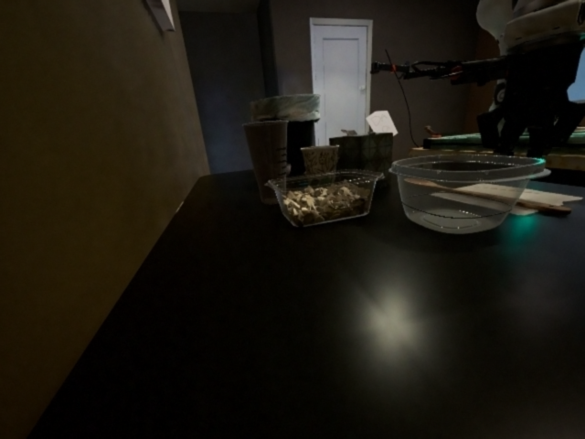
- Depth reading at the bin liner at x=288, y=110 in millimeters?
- 818 millimeters
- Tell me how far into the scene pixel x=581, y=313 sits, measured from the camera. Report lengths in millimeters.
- 173 millimeters
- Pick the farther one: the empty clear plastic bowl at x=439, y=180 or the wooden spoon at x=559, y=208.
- the wooden spoon
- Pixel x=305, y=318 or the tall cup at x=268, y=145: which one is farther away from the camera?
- the tall cup at x=268, y=145
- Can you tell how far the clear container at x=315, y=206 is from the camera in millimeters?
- 365 millimeters
